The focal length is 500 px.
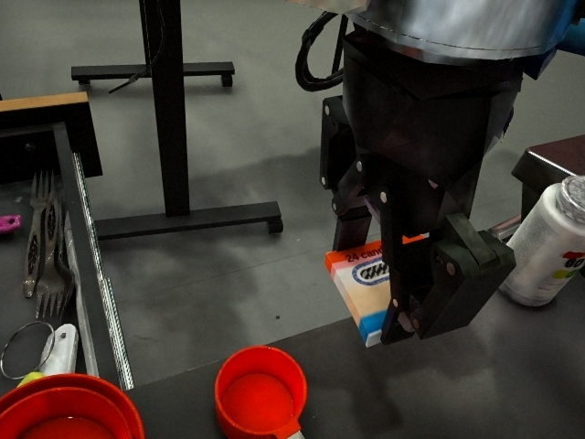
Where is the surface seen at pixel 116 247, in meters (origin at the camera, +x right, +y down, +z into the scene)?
(-0.495, 0.078, 1.411)

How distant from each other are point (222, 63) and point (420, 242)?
1812 mm

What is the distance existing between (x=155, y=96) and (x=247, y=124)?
0.76 m

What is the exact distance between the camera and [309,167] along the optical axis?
1.73 meters

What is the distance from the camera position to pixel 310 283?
1415mm

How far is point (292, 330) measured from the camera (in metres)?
1.31

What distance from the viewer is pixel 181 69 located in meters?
1.06

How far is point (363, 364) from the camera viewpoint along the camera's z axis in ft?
1.13

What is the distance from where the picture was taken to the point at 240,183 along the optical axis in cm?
164.0

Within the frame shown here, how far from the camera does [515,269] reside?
1.248ft

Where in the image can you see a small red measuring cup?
[258,387]

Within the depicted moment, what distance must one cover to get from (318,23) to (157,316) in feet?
3.67

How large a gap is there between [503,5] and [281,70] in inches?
80.18

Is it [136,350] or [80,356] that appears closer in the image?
[80,356]

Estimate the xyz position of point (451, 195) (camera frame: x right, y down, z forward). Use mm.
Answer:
(67, -10, 211)

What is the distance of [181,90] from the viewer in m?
1.10

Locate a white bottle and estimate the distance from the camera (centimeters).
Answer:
(553, 247), 34.7 centimeters

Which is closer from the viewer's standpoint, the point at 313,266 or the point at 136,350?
the point at 136,350

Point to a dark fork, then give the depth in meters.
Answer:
(41, 207), 0.562 meters

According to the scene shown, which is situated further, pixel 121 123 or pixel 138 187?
pixel 121 123
